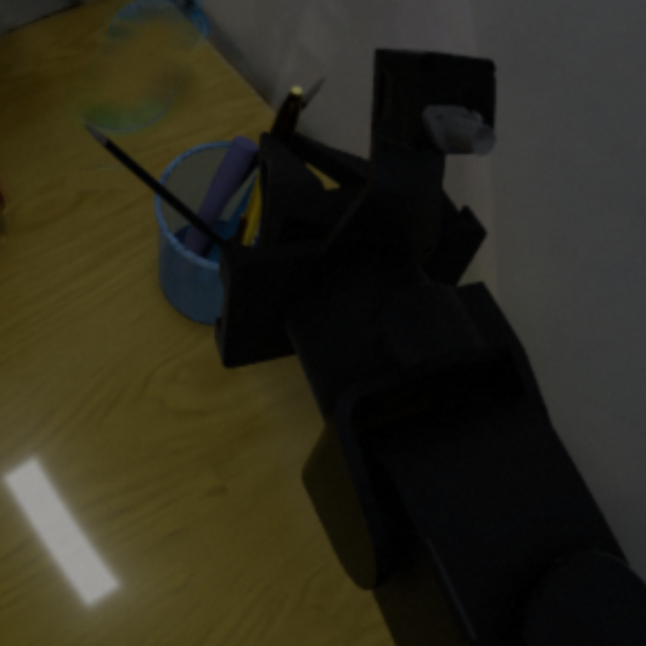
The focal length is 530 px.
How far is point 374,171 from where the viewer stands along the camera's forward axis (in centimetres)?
14.5

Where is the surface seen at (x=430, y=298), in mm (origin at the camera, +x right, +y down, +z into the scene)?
(34, -8, 164)

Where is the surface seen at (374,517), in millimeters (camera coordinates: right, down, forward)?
(14, 52, 136)

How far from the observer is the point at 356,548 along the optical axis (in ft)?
0.478

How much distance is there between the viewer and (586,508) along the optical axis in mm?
137

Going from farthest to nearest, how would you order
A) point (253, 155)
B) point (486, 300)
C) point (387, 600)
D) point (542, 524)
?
1. point (253, 155)
2. point (486, 300)
3. point (387, 600)
4. point (542, 524)

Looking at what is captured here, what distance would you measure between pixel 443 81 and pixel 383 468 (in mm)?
101

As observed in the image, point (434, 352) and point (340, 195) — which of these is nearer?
point (434, 352)

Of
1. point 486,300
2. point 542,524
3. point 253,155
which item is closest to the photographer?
point 542,524

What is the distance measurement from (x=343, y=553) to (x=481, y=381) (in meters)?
0.076

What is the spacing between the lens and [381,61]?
0.128 meters

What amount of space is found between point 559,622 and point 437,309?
0.098m

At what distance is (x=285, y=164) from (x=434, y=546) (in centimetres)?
14.9

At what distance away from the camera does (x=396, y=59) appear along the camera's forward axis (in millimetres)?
121

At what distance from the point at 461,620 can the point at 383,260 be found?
116 mm

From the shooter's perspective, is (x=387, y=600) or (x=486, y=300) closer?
(x=387, y=600)

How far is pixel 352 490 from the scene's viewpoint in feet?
0.459

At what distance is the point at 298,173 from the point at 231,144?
13.9cm

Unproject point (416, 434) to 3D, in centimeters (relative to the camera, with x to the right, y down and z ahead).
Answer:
(2.7, 3.2, 14.9)

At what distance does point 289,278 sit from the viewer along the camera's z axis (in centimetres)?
17.5

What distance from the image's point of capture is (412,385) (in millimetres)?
156

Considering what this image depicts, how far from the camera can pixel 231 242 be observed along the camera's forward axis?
166mm

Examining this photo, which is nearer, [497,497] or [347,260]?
[497,497]
